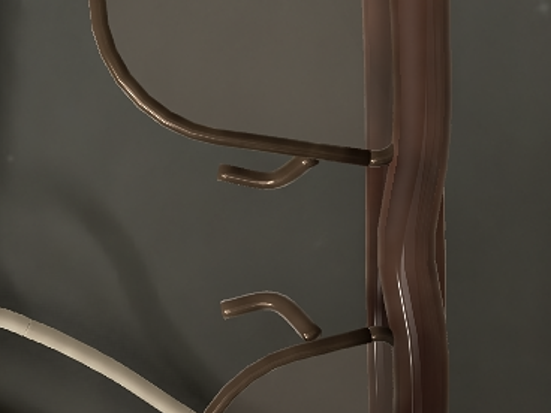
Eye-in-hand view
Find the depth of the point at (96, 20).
Close to 3.4 inches.
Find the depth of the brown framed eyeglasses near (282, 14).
Close to 3.4 inches.
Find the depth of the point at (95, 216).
Close to 7.0 inches.
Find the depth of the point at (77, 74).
Close to 7.0 inches.
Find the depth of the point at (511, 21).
Close to 6.7 inches.
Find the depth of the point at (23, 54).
Close to 7.0 inches.
